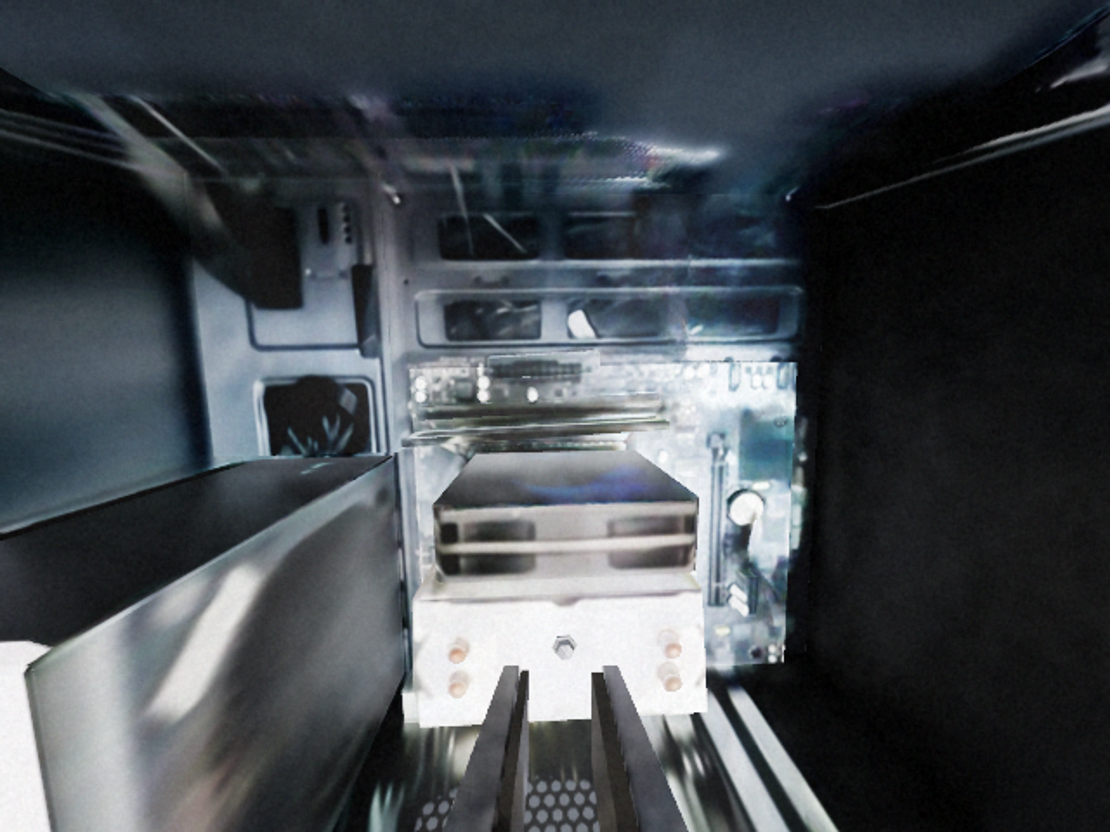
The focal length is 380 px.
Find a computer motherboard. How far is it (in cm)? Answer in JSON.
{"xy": [531, 493], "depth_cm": 12.8}
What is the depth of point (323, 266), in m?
0.201
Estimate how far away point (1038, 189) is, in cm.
13.4
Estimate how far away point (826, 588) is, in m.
0.238
